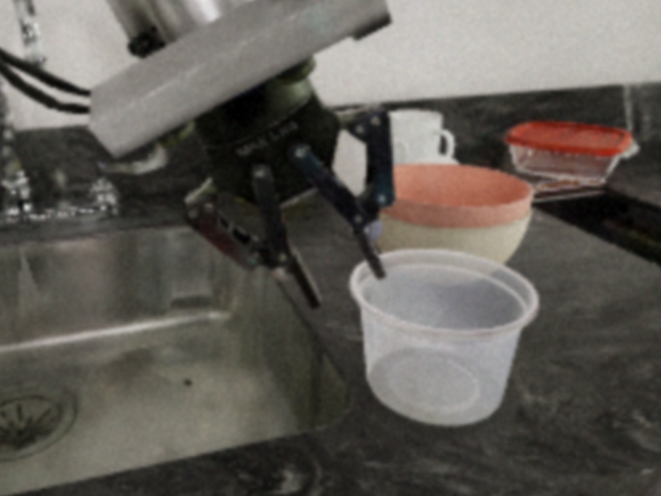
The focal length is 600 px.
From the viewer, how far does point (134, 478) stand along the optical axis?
13.59 inches

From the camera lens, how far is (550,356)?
0.479 m

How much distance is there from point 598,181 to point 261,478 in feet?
2.324

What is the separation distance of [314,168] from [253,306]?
14.41 inches

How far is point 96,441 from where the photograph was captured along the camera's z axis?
1.893 ft

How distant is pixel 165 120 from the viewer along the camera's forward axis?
0.802 ft

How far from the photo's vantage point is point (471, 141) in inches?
38.34

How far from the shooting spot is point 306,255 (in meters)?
0.631

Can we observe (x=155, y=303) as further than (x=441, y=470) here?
Yes

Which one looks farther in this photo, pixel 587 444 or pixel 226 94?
pixel 587 444

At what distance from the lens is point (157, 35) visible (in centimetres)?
28.4

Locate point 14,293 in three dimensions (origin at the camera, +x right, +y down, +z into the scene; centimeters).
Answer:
(-36.8, 5.3, 66.1)

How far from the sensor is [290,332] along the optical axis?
1.835 ft

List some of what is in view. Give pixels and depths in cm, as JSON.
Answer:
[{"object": "food container", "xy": [561, 165], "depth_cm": 86.9}, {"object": "translucent plastic tub", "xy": [460, 311], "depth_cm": 46.4}, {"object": "bowl", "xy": [415, 192], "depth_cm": 63.8}]

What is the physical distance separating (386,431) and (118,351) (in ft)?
1.404

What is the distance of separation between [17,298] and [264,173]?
1.548ft

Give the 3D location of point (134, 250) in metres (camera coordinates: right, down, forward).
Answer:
(-0.238, 0.003, 0.698)

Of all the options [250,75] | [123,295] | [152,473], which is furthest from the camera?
[123,295]
